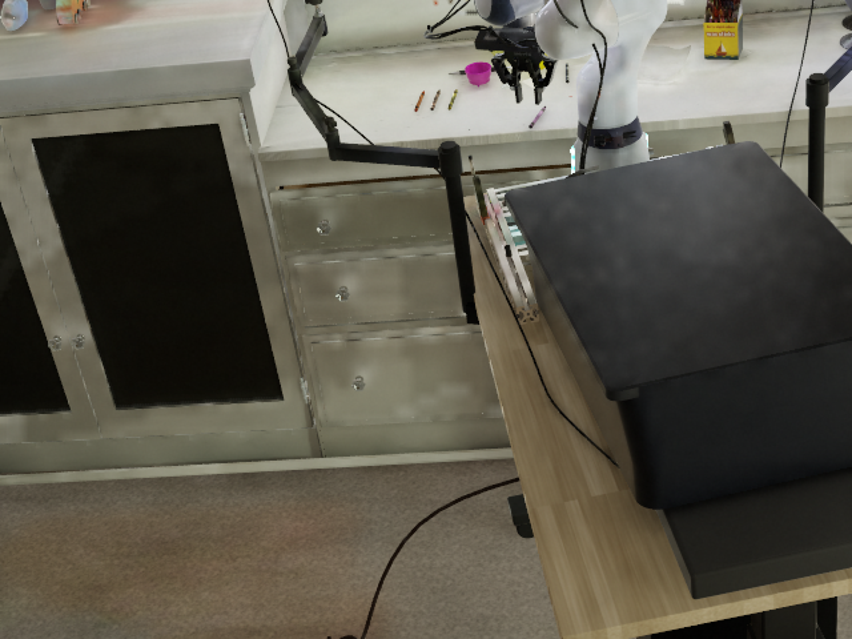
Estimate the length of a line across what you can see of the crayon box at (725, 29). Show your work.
Physical size ≈ 8.0 cm
Edges: (704, 29), (742, 29)
Size in the image = 742 - 704 = 38 px
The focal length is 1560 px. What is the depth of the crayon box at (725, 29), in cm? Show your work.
Distance = focal length * physical size / size in the image = 1560 * 8.0 / 38 = 328.4 cm
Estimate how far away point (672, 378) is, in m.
2.106
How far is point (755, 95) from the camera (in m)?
3.203
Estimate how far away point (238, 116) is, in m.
3.255
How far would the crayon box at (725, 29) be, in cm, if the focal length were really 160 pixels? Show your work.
Distance = focal length * physical size / size in the image = 160 * 8.0 / 38 = 33.7 cm
